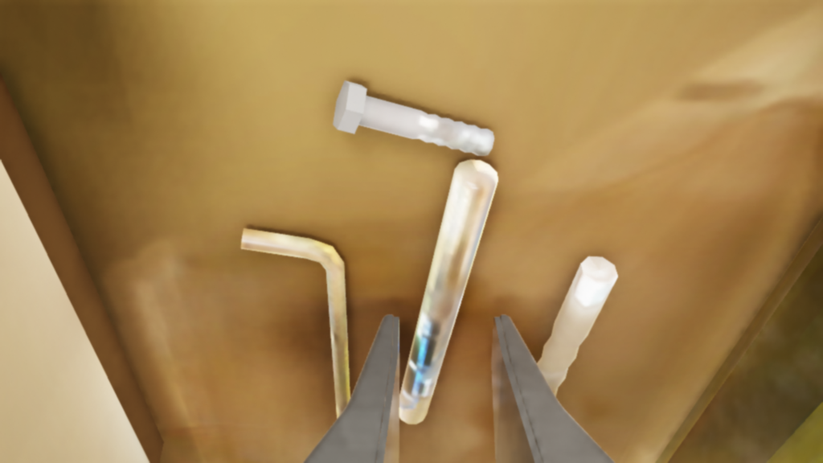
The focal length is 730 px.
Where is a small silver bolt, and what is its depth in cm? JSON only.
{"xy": [418, 125], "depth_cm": 10.7}
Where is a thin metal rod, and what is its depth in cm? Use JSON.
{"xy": [454, 268], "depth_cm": 12.8}
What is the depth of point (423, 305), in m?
0.139
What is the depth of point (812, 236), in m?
0.133
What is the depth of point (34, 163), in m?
0.113
